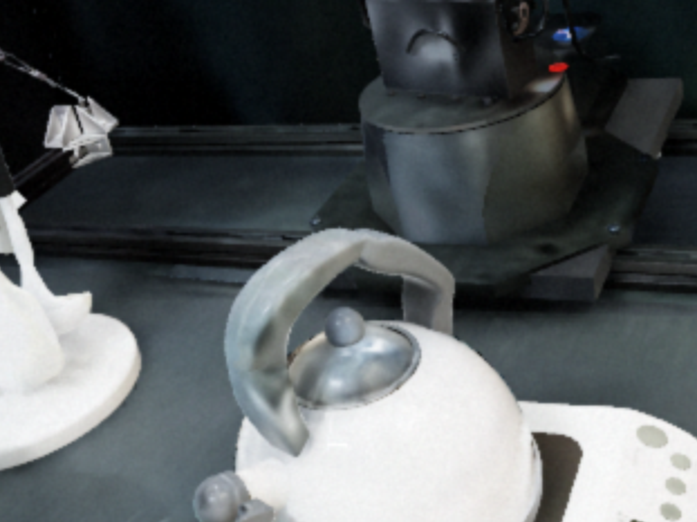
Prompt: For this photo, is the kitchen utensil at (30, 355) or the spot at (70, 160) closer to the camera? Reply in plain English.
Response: The kitchen utensil at (30, 355) is in front.

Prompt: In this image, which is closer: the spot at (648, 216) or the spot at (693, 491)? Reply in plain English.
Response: Going with the spot at (693, 491).

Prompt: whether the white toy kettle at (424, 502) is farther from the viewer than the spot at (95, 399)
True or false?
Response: False.

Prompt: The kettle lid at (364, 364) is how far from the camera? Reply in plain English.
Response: About 40.3 centimetres.

